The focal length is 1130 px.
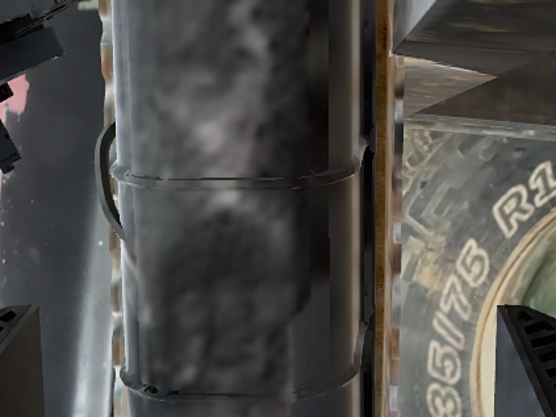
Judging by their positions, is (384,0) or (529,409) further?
(384,0)

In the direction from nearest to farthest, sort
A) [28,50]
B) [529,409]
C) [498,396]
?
[529,409] < [498,396] < [28,50]

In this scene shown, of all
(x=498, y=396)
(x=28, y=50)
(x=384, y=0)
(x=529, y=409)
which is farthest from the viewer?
(x=28, y=50)

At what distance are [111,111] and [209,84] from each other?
0.041 m

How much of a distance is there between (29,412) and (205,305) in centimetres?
3.3

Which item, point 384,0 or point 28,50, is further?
point 28,50

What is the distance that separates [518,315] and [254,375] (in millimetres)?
40

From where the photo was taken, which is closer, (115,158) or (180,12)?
(180,12)

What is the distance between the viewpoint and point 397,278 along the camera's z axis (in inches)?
7.76

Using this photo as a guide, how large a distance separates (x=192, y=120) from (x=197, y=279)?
2.2cm

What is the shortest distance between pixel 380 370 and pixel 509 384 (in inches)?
1.94

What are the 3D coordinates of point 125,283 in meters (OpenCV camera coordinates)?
(-0.022, 0.011, 0.167)

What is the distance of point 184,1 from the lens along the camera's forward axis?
0.151 meters

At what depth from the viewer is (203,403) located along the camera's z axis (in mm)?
164

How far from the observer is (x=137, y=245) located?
16.2 centimetres

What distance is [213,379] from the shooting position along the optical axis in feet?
0.535

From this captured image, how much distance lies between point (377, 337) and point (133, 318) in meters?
0.056

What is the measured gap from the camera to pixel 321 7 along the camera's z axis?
15.3cm

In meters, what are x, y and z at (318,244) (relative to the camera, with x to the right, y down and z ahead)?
(0.006, 0.005, 0.160)

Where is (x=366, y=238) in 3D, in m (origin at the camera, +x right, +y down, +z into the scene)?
(0.015, 0.005, 0.188)

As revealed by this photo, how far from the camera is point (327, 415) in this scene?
0.167m

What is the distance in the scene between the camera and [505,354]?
0.164 m

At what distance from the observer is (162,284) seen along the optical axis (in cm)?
16.1
